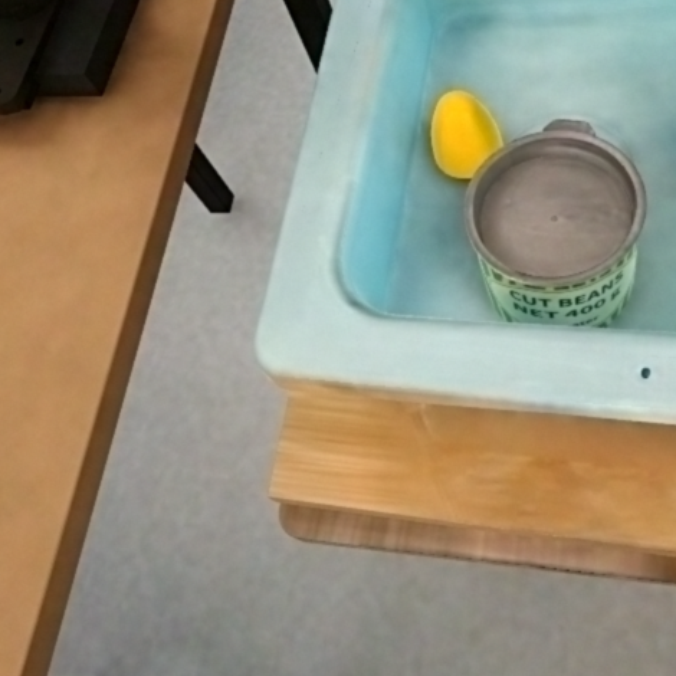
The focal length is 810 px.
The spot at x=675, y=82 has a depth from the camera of 0.354 m.
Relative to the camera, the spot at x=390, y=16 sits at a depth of 0.346 m.
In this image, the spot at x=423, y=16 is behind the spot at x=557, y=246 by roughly 0.094 m.
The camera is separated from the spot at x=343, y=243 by 0.309 m.
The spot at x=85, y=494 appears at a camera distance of 0.436 m.
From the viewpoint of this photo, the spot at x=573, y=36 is 0.379 m away.
